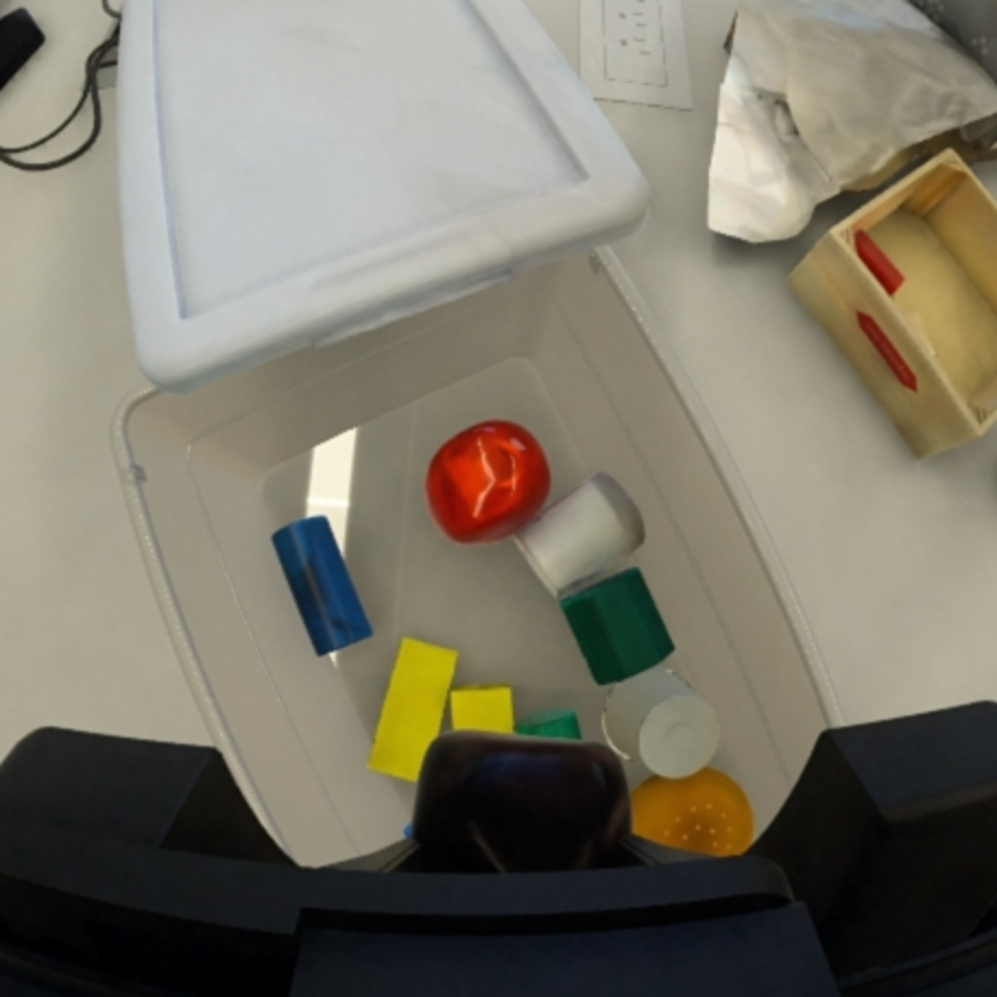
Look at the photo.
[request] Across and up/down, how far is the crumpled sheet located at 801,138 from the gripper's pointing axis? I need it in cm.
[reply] 17.1 cm to the right, 19.9 cm up
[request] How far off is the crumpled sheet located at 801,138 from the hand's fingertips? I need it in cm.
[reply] about 37.8 cm
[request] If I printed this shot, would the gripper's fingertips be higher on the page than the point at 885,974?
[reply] yes
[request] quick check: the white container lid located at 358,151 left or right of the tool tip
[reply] left
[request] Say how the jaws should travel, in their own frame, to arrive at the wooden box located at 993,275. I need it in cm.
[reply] 31.1 cm to the right, 13.4 cm up, 25.6 cm forward
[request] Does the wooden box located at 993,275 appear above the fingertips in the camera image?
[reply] yes
